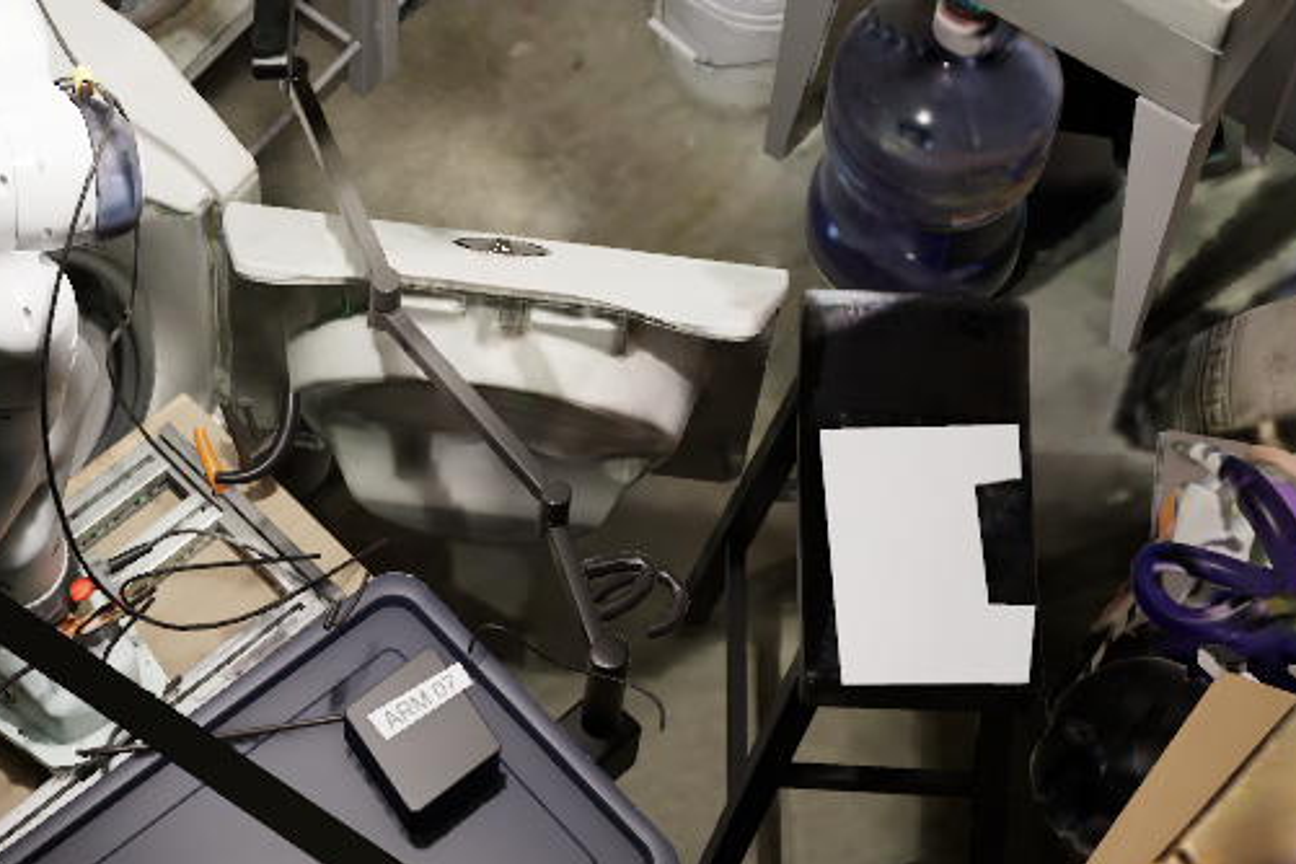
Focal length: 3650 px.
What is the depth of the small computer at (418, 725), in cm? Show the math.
Physical span: about 12.4 cm
Endpoints: (385, 677), (466, 796)
Span in pixels = sqrt((466 - 385)^2 + (796 - 677)^2) = 144 px
Distance = focal length * physical span / span in pixels = 3650 * 12.4 / 144 = 314.3 cm
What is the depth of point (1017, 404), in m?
3.686
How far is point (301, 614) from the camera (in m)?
3.362
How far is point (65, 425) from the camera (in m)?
3.037
